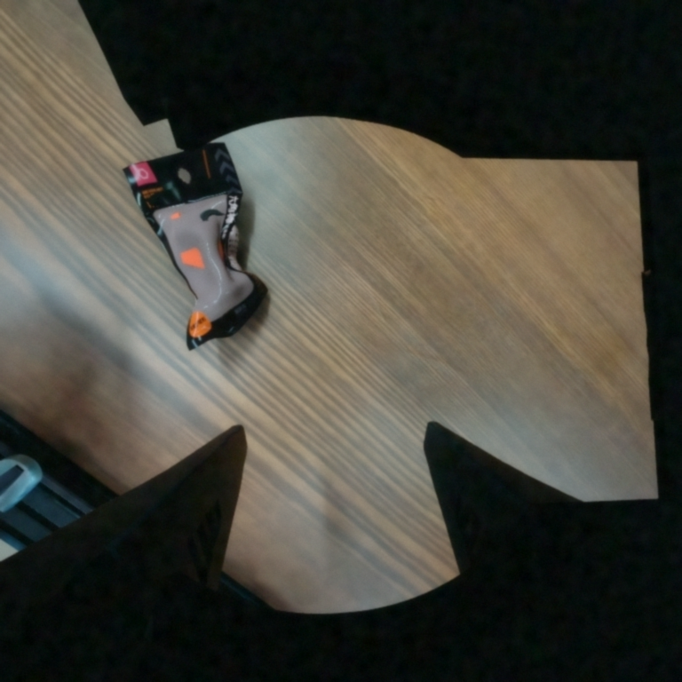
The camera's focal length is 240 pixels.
Based on the wrist camera, what up or down move of the end effector aligns it with the point at <35, 467>? Report lengths in cm.

down by 7.4 cm

Which is in closer range of the fingertips, the point at <475, 232> or the point at <233, 369>?

the point at <233, 369>

Tell me the sideways distance I'd have to cover to line up with the point at <35, 467>. Report lengths in cm.

left by 22.1 cm

In gripper-forward terms, how far away is the point at <35, 467> from the tips? Report lengths in cm.

5.6 cm

